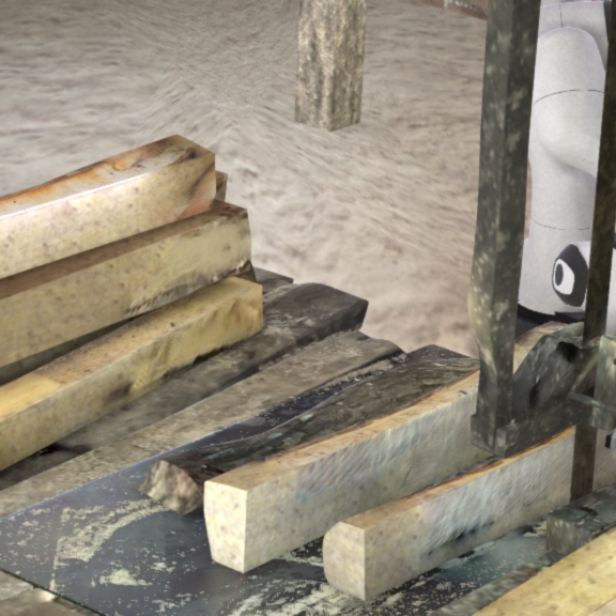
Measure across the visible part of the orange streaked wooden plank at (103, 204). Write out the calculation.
True span ≈ 12.5 cm
Endpoints: (90, 164), (115, 240)
Apparent span = √((115 - 90)² + (240 - 164)²) = 80 px
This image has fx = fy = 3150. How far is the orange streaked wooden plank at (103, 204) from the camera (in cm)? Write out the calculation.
Depth = focal length · true span / apparent span = 3150 · 12.5 / 80 = 492.2 cm
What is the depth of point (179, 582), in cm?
410.9
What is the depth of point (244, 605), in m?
4.056
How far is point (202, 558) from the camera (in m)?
4.178
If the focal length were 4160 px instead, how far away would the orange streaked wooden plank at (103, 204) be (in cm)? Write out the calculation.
Depth = focal length · true span / apparent span = 4160 · 12.5 / 80 = 650.0 cm
